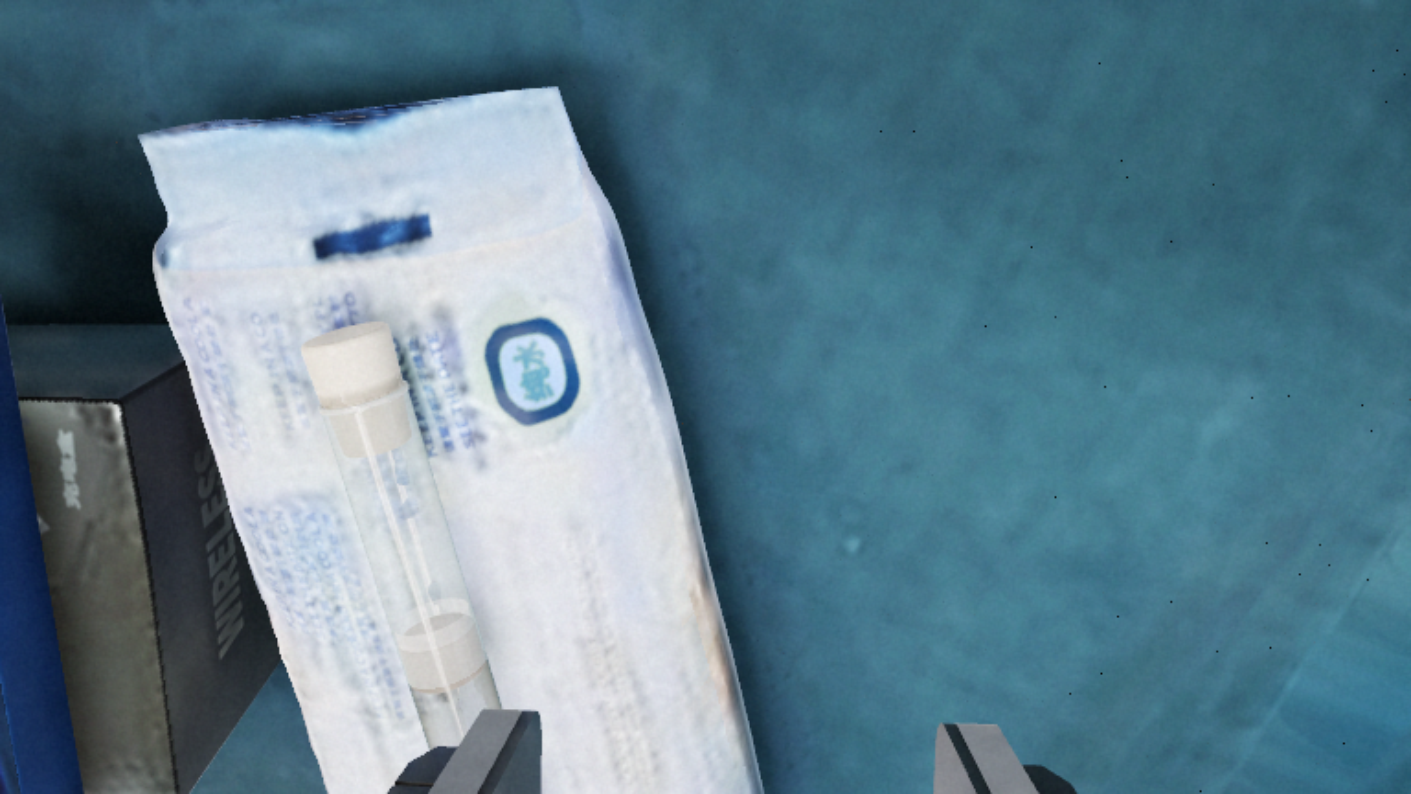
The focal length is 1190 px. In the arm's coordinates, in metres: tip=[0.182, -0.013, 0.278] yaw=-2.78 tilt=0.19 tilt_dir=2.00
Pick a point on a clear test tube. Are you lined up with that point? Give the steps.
Clear test tube: pixel (447, 627)
Where the gripper would land: (735, 367)
Error right in the picture ≈ -0.067 m
Error up in the picture ≈ -0.045 m
Picture right, in the arm's axes = (cos(yaw), sin(yaw)) = (cos(-2.78), sin(-2.78)) = (-0.935, -0.354)
Picture up, in the arm's axes = (-sin(yaw), cos(yaw)) = (0.354, -0.935)
Move = error right · picture right + error up · picture up = -0.067 · (-0.935, -0.354) + (-0.045) · (0.354, -0.935) = (0.047, 0.066) m
New position = tip + move = (0.182, -0.013) + (0.047, 0.066) = (0.229, 0.053) m
Length of the move = √(0.047² + 0.066²) = 0.081 m
Lined up (within 0.02 m)? 0.081 ≥ 0.02, so no
